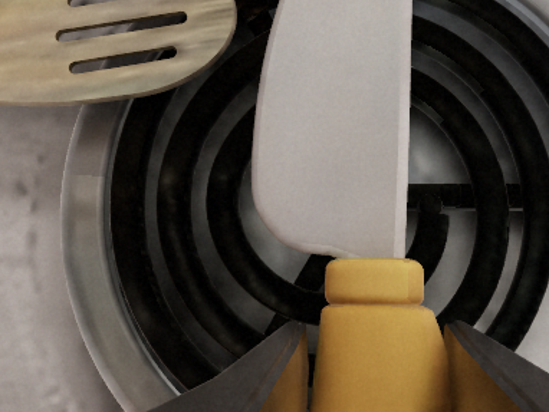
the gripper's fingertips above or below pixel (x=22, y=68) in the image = below
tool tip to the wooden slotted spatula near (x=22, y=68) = 0.10 m
